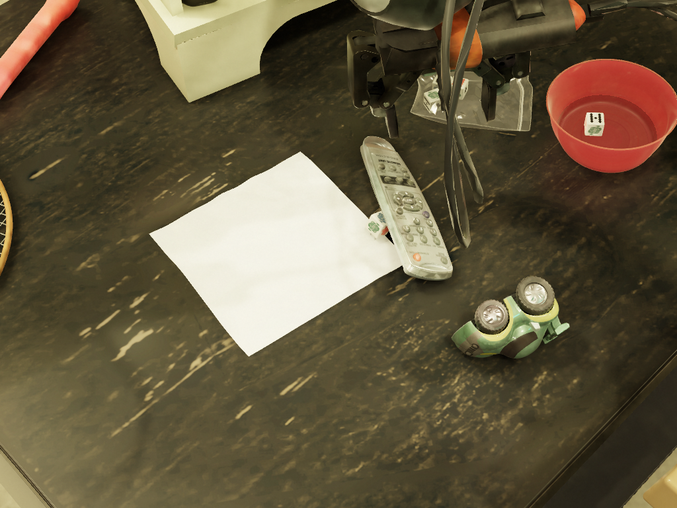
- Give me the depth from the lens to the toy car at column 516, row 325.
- around 795 millimeters
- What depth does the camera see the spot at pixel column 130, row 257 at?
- around 912 millimeters
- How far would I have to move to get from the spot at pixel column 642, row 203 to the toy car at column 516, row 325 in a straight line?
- around 212 millimeters
